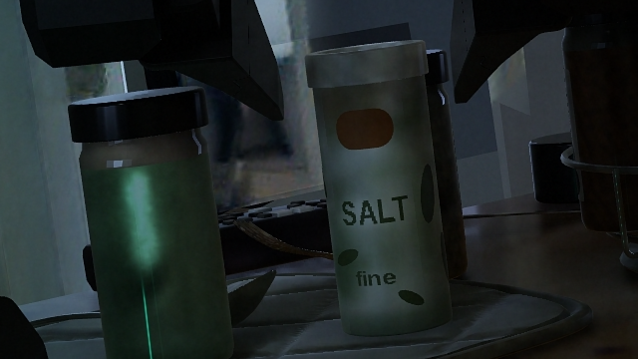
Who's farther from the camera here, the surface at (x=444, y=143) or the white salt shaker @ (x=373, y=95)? The surface at (x=444, y=143)
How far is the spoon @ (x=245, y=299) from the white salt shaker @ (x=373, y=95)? 8.6 cm
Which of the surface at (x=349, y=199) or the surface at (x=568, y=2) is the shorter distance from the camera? The surface at (x=568, y=2)
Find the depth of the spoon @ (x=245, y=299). 64.3 cm
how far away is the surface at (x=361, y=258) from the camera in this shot 62.3 cm
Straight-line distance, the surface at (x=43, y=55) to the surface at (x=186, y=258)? 8.9 cm
